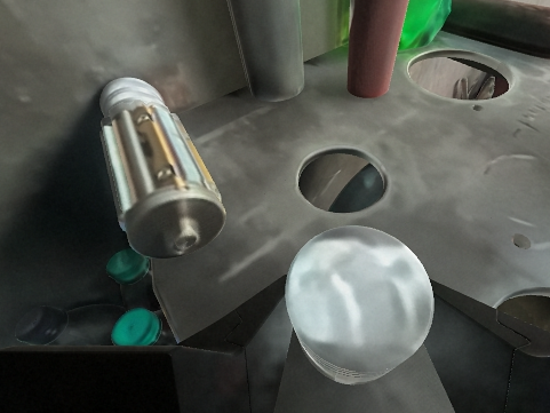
### Give me the range from the camera to the spot at pixel (153,116).
0.18 m

### Can you tell how far the grey tube at (273,28) is from the camera?
0.20 m

### camera to the spot at pixel (380,10) distance pls
0.17 m

### Which sits closer to the camera, the brown rod at (512,25) or the dusty red tube at (377,30), in this frame?
the dusty red tube

### Estimate the real-world distance between the grey tube at (273,28) and the brown rod at (512,25).
0.24 m

### is the spot at pixel (249,316) behind the spot at pixel (358,49) depth-wise
Reply YES or NO.
NO

### Distance from camera: which is greater, the spot at pixel (503,92) or the spot at pixel (258,301)?
the spot at pixel (503,92)

### What is the depth value of the spot at pixel (507,382)?
0.05 m

